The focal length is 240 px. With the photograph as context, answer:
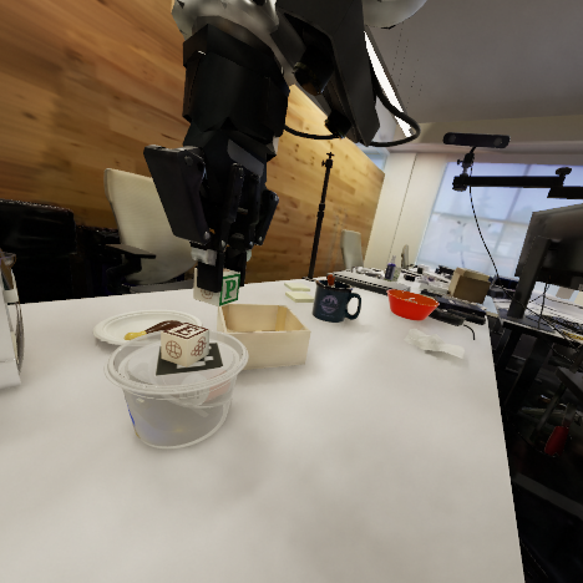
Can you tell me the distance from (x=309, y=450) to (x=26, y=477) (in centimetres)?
22.4

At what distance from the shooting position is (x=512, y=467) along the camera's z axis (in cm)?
100.3

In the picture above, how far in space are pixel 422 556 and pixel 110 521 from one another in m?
0.229

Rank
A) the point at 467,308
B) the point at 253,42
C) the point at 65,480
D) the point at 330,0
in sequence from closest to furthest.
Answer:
the point at 330,0
the point at 253,42
the point at 65,480
the point at 467,308

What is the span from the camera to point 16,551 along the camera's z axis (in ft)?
0.531

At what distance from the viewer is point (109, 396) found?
0.297 meters

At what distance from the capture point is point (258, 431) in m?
0.257

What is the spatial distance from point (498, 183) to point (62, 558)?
974 millimetres

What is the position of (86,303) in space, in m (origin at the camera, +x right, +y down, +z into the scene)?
(-0.386, 0.039, 0.551)

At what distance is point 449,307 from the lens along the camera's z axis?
36.21 inches

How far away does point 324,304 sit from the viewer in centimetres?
60.4

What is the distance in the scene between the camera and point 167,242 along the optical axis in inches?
62.47

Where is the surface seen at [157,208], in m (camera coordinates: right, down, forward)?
(-0.719, -0.441, 1.602)

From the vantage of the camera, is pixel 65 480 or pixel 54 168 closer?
pixel 65 480

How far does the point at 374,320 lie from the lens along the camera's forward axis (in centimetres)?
67.2

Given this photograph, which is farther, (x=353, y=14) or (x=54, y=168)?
(x=54, y=168)

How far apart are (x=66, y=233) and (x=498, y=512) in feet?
6.258
